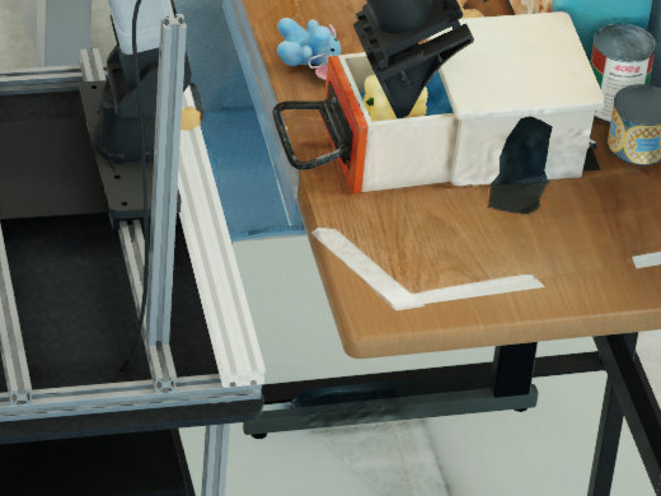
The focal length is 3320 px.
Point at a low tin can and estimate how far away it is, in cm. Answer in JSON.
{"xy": [631, 117], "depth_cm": 329.6}
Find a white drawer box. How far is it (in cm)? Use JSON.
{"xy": [516, 71], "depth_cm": 325.4}
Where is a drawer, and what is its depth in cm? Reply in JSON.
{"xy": [388, 157], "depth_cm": 322.7}
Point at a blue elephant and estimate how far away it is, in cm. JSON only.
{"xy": [291, 50], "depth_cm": 335.9}
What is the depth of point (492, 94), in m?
3.222
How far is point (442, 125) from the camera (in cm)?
322.2
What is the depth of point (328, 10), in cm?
346.9
